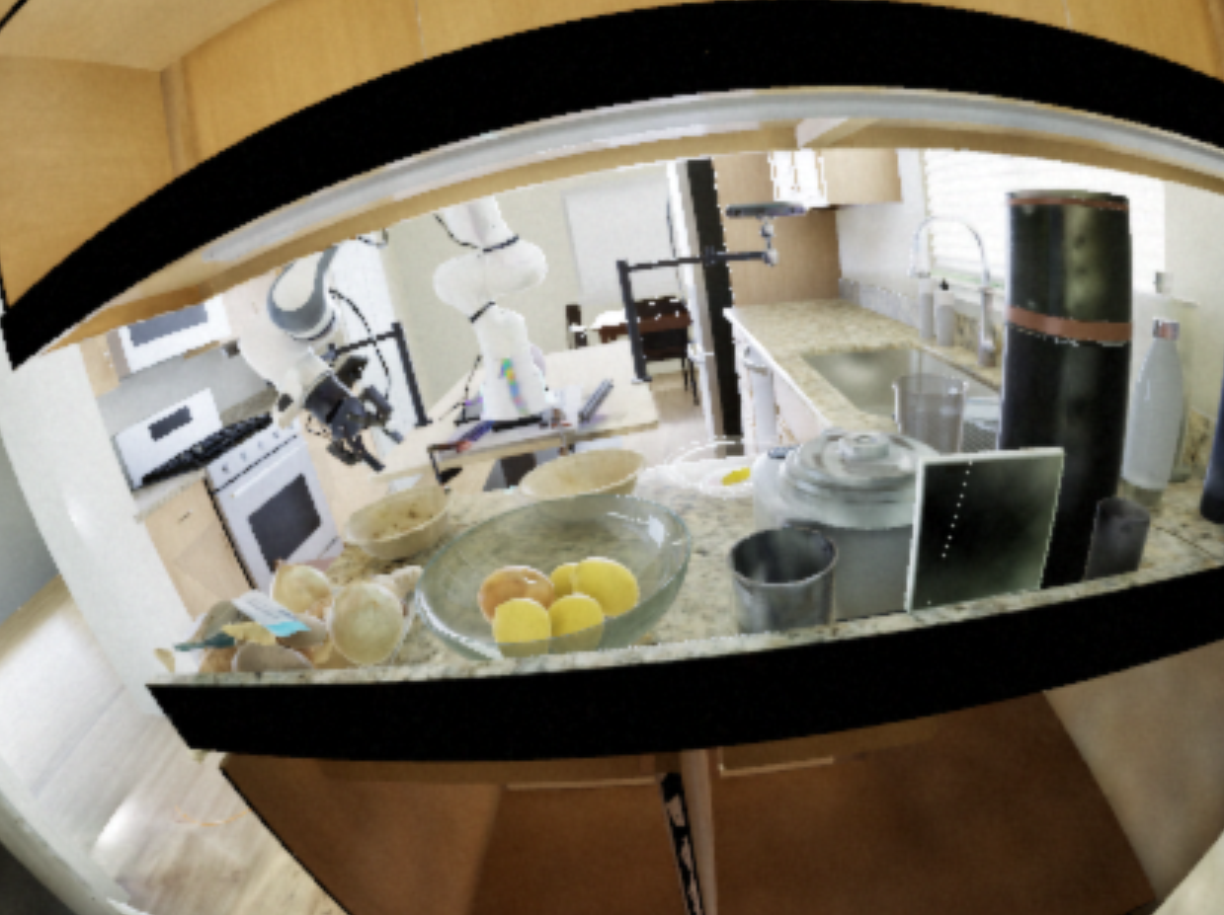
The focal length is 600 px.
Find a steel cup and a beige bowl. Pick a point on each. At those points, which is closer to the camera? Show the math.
Steel cup: pixel (798, 587), depth ≈ 44.1 cm
Beige bowl: pixel (377, 522), depth ≈ 99.2 cm
Compare the depths: 44.1 < 99.2
Answer: steel cup
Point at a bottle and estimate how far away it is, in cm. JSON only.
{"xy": [1142, 487], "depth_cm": 64.1}
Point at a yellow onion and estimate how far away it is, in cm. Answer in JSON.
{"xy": [371, 626], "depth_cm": 60.2}
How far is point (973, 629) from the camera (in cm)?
41.5
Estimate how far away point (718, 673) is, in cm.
44.4
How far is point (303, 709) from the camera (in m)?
0.50
